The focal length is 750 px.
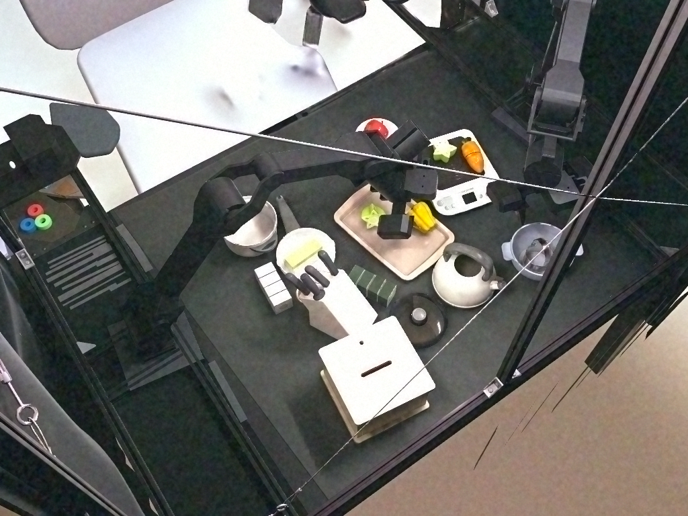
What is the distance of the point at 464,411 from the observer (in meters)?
1.327

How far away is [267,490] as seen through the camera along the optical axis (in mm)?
1265

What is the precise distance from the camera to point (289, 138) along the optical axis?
165.2cm

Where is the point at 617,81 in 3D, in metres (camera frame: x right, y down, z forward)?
(0.601, -0.387, 1.655)

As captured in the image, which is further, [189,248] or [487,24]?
[487,24]

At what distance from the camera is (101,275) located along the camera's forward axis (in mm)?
1489

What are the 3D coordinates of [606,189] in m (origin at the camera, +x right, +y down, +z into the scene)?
(0.284, -0.075, 0.817)

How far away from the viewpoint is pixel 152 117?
0.326 metres

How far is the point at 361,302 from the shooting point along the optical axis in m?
1.377

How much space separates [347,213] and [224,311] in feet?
1.060

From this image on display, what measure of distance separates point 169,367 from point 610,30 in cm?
113.3

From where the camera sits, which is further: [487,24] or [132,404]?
[487,24]

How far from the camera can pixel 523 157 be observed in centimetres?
162.0

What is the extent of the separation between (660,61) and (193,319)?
1013 millimetres

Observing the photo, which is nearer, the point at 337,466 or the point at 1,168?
the point at 337,466

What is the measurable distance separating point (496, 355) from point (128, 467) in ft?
2.790

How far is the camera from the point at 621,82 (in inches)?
64.62
